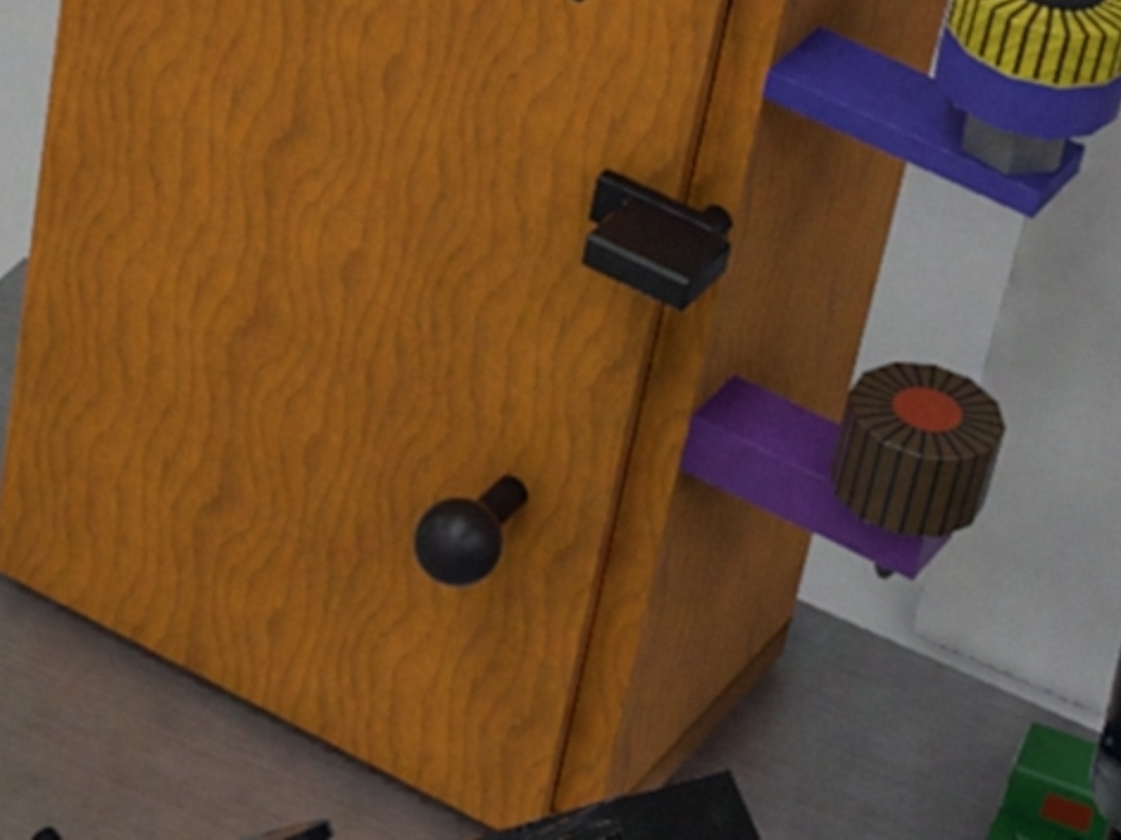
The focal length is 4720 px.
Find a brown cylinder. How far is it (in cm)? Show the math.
Pixel: (941, 436)
Endpoints: (840, 428), (994, 471)
Apparent size = sqrt((994 - 840)^2 + (471 - 428)^2) = 160 px
True size ≈ 4.1 cm
Distance from the camera = focal length * true size / apparent size = 4720 * 4.1 / 160 = 121.0 cm
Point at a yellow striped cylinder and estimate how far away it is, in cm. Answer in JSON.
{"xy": [1076, 22], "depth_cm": 112.1}
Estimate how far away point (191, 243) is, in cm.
128.1
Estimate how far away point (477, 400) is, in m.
1.257
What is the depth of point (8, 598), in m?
1.378
